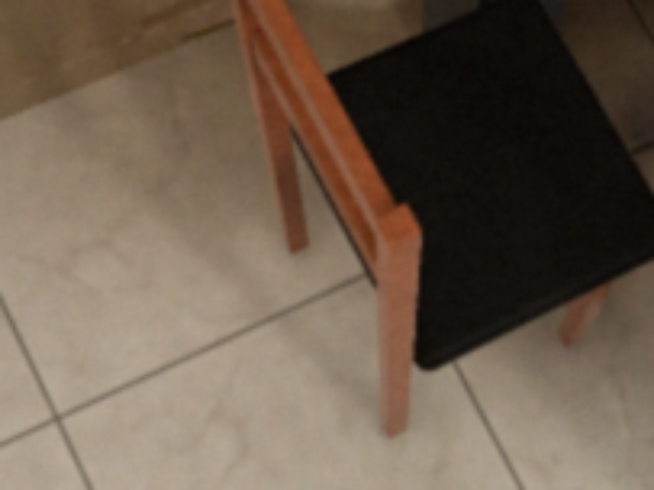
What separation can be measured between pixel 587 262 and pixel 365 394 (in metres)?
0.501

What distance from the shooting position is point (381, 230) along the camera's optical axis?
1161 millimetres

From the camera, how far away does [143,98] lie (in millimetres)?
2131

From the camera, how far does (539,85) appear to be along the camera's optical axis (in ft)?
5.423

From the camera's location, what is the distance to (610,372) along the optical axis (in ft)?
6.473

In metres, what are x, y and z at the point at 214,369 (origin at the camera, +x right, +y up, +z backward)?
(-0.151, -0.172, -1.999)

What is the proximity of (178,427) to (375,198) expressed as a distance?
870 mm

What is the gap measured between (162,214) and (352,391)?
1.216 ft

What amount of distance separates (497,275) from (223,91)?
2.271ft

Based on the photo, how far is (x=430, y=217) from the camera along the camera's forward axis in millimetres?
1606

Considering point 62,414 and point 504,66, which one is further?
point 62,414

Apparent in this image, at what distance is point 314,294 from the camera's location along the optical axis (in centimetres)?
202.7

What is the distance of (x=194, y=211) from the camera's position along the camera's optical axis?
2073 mm

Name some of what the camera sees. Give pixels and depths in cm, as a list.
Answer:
- chair (455, 249): 159.3 cm

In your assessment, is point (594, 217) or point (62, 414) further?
point (62, 414)

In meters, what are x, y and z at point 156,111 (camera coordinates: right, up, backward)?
(-0.238, 0.191, -2.124)

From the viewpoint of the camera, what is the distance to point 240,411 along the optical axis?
1.979 metres
